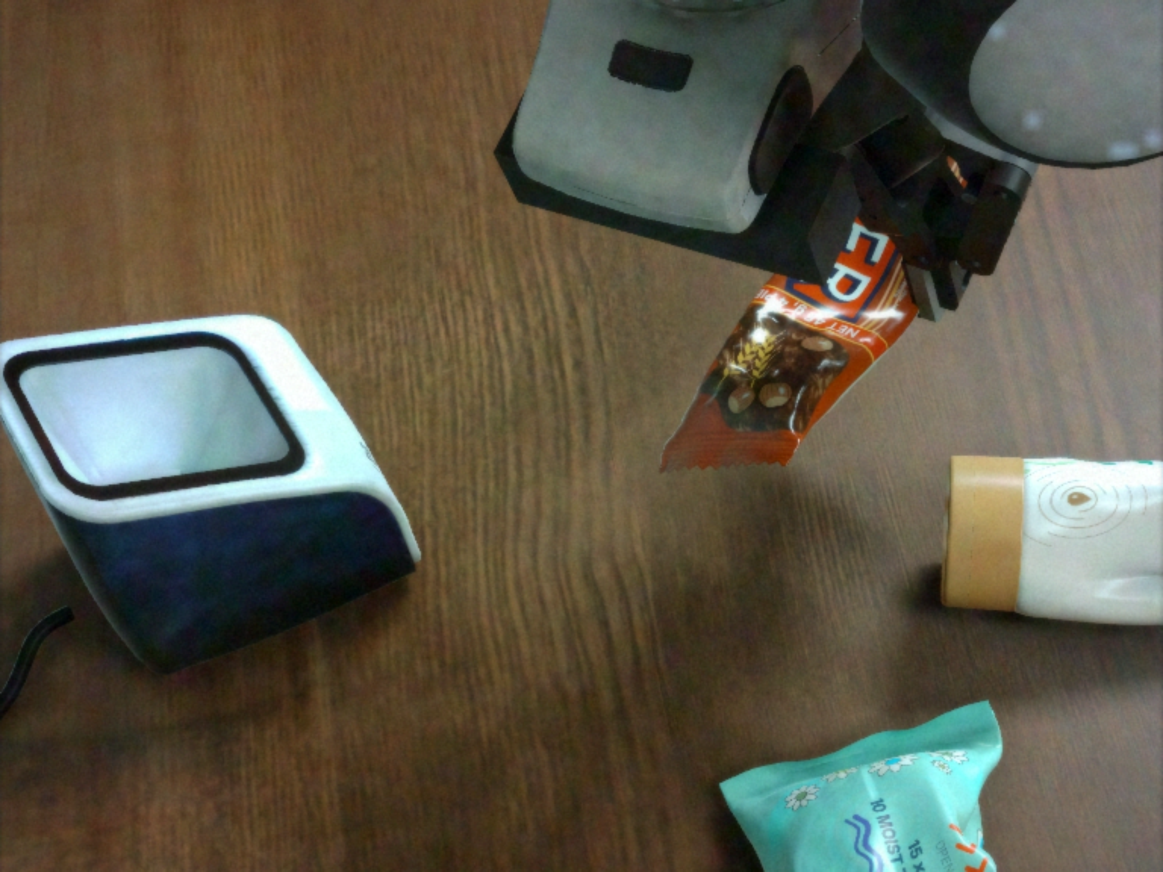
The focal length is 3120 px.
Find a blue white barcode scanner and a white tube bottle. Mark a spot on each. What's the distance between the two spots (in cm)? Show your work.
Blue white barcode scanner: pixel (146, 445), depth ≈ 98.9 cm
White tube bottle: pixel (1025, 518), depth ≈ 93.6 cm
Gap across the image ≈ 27.2 cm
Depth gap = 98.9 − 93.6 = 5.3 cm
Distance = √(gap across the image² + depth gap²) = √(27.2² + 5.3²) = 27.7 cm
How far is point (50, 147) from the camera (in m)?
1.170
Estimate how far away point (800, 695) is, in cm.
95.4
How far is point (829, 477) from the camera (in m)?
1.015
